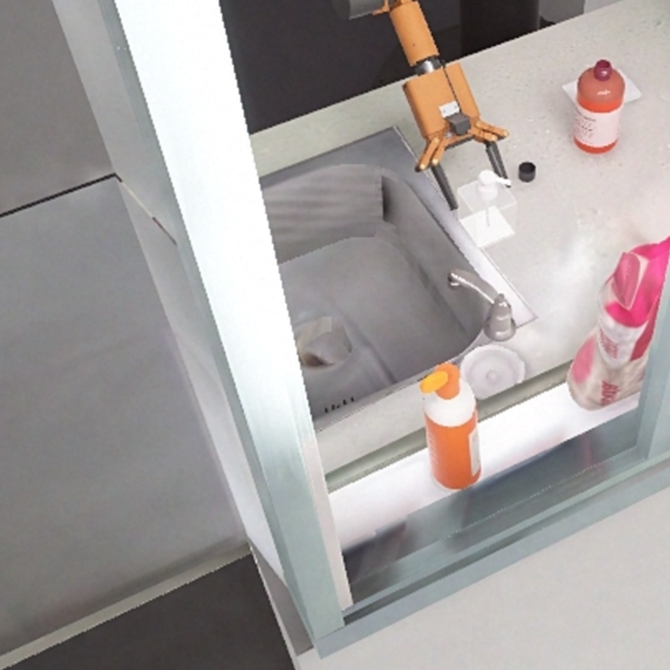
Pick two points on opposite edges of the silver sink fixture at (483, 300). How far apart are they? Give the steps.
True size ≈ 11.3 cm
Edges: (461, 270), (512, 338)
Apparent size = sqrt((512 - 461)^2 + (338 - 270)^2) = 85 px
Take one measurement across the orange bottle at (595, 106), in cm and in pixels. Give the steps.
True size ≈ 6.6 cm
Edges: (575, 104), (621, 109)
Apparent size = sqrt((621 - 575)^2 + (109 - 104)^2) = 46 px
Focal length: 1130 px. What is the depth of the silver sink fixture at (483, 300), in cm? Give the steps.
Depth = focal length * true size / apparent size = 1130 * 11.3 / 85 = 150.2 cm
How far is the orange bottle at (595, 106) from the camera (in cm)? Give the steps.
Depth = focal length * true size / apparent size = 1130 * 6.6 / 46 = 162.1 cm
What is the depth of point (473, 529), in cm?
120.2
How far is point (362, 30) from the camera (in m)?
3.16
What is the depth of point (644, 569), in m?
1.53
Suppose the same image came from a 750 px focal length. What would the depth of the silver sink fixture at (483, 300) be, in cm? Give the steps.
Depth = focal length * true size / apparent size = 750 * 11.3 / 85 = 99.7 cm
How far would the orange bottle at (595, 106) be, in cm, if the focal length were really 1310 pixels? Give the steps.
Depth = focal length * true size / apparent size = 1310 * 6.6 / 46 = 188.0 cm
